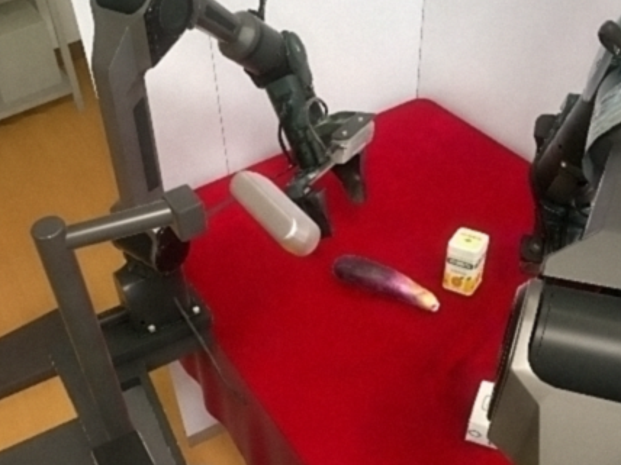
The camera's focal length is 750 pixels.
In this picture, how far from the camera is the eggplant located at column 356, row 274?

111.5cm

70cm: is point column 205, row 191 farther than that from the camera? Return a boolean.

True

What's the depth to point column 597, row 358?

39.9cm

depth of point column 266, row 297

113.3cm

which of point column 447, row 128 and point column 399, row 325 does the camera see from farther away

Point column 447, row 128

the camera and point column 205, row 357 less than 240cm apart? Return a boolean.

True

